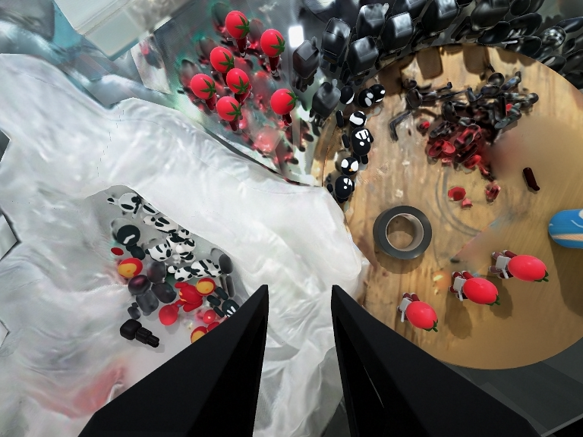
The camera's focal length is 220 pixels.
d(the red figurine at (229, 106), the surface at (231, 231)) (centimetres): 13.8
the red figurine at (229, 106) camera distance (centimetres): 24.0
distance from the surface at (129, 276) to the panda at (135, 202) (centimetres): 9.0
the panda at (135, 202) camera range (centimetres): 27.0
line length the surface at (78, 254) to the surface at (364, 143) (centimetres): 34.6
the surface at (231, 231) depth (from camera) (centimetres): 22.7
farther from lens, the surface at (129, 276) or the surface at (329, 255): surface at (129, 276)
